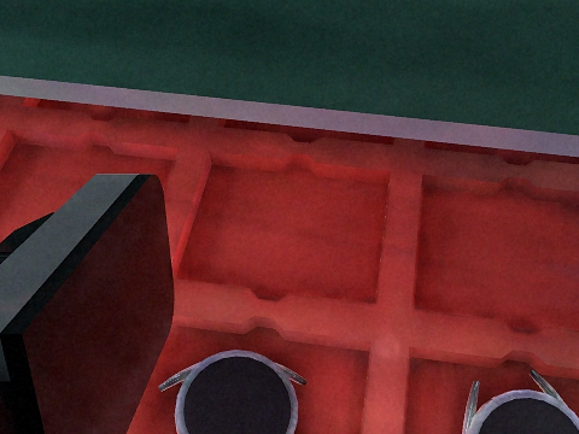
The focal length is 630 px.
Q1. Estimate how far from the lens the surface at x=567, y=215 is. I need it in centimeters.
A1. Close to 29.5 cm.

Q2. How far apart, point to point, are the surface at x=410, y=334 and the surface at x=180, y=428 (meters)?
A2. They're about 0.097 m apart.

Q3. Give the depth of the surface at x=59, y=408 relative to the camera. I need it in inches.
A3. Maybe 2.0 in.

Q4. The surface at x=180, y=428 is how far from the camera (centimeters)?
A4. Estimated at 22.9 cm.

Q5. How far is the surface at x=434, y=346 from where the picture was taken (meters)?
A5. 0.251 m or so.

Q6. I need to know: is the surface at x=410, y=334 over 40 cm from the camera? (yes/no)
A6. no

